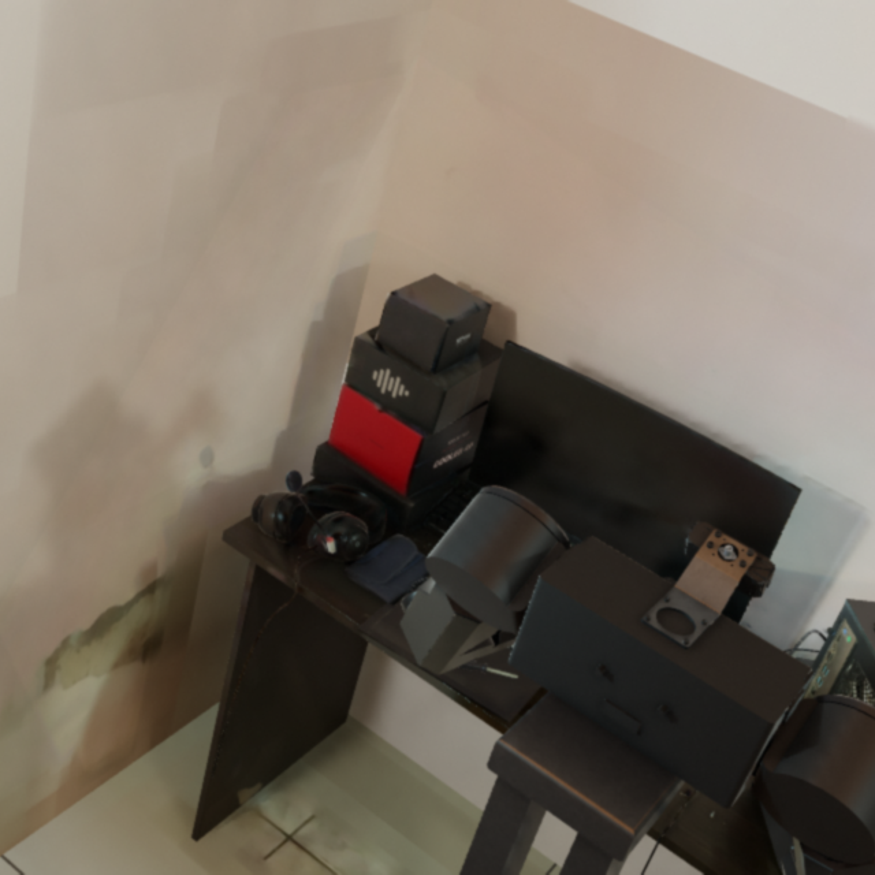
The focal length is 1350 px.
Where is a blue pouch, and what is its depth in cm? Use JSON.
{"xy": [371, 573], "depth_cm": 228.9}
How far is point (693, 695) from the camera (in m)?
1.264
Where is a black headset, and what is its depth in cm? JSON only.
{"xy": [279, 513], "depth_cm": 227.2}
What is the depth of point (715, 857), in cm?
195.7
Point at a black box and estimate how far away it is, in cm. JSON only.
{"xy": [427, 339], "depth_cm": 229.9}
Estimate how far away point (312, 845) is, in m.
2.756
